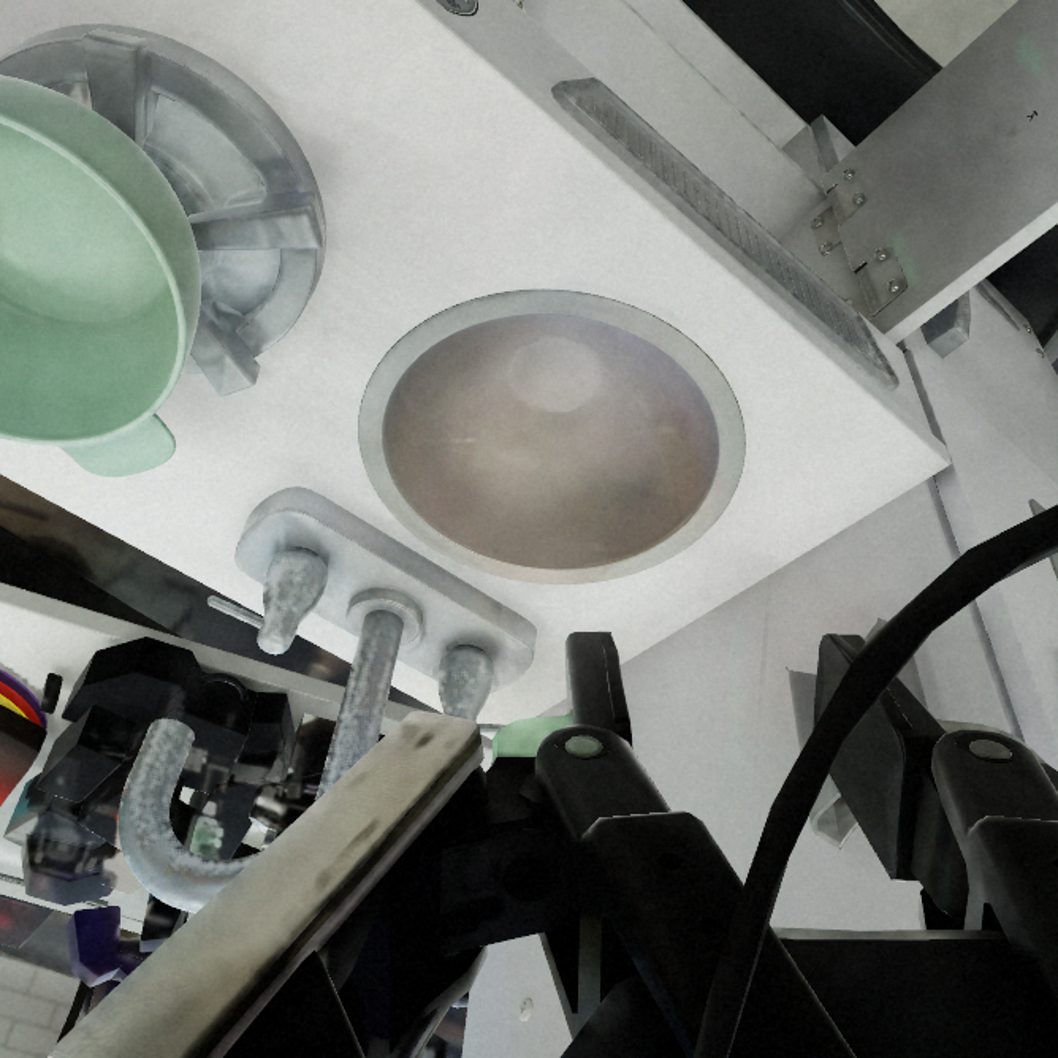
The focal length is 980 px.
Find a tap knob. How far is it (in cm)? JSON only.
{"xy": [458, 686], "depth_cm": 46.9}
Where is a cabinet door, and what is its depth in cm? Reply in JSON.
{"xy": [909, 176], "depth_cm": 53.1}
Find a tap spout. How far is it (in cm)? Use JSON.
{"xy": [152, 764], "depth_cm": 40.9}
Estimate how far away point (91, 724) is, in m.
0.928
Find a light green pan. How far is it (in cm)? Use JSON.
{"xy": [27, 239], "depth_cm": 33.3}
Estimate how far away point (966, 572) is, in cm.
8.9
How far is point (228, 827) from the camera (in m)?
1.023
